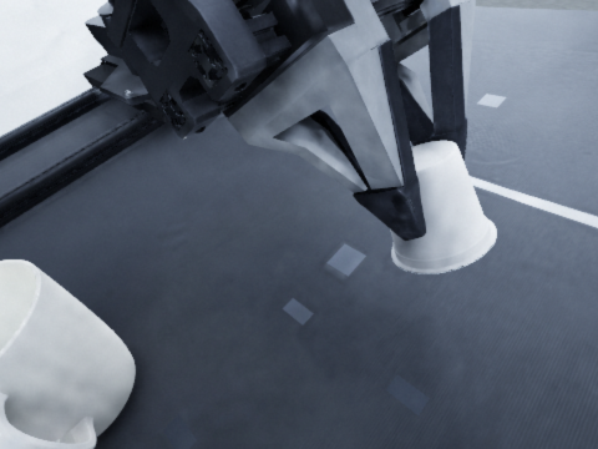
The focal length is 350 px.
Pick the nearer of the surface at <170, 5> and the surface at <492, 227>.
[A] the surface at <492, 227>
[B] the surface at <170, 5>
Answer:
B
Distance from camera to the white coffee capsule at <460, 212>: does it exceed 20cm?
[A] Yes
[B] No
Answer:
B
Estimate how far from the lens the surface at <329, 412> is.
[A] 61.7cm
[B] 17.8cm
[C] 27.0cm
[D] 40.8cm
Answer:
B
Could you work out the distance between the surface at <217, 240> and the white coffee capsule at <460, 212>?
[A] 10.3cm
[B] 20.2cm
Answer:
B
